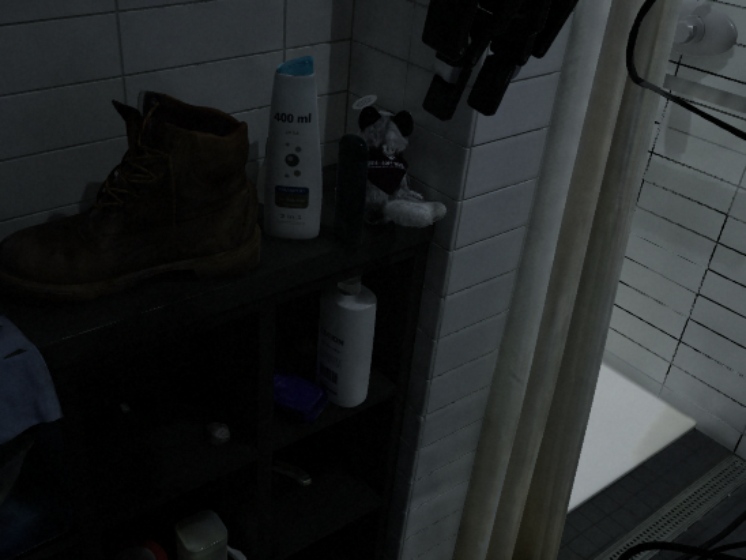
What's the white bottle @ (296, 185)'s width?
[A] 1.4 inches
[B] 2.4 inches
B
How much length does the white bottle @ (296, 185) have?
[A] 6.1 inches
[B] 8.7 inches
B
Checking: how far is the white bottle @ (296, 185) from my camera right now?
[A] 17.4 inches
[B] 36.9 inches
B
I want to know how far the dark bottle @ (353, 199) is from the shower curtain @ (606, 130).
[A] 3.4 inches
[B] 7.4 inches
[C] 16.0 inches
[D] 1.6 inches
C
